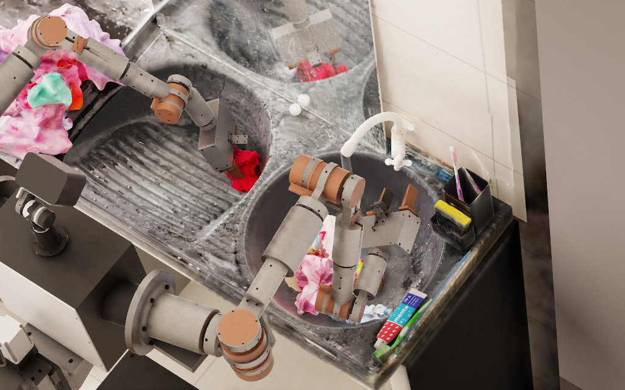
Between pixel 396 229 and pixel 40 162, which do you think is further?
pixel 396 229

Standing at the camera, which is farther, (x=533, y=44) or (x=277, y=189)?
(x=277, y=189)

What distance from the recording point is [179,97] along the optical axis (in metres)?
4.38

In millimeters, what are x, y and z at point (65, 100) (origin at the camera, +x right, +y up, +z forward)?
(-561, 214, 4551)

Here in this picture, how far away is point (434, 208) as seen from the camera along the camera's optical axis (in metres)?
4.27

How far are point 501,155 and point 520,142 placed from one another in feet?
0.34

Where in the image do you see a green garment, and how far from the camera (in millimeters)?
[53,92], 4509 millimeters

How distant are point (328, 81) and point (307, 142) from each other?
192 millimetres

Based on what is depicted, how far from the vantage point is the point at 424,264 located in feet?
14.69

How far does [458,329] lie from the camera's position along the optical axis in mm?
4405

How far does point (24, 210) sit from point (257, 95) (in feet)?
2.93

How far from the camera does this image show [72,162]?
459.8 centimetres

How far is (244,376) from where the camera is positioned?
3930mm

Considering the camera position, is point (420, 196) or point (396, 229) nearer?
point (396, 229)

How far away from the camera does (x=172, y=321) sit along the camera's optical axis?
12.814 feet

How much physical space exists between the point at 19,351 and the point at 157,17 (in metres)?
1.03

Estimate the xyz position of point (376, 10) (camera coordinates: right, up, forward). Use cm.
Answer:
(13.0, 37.5, 405.4)

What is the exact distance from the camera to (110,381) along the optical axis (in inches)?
194.73

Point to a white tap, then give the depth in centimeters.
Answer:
(406, 124), 435.3 centimeters
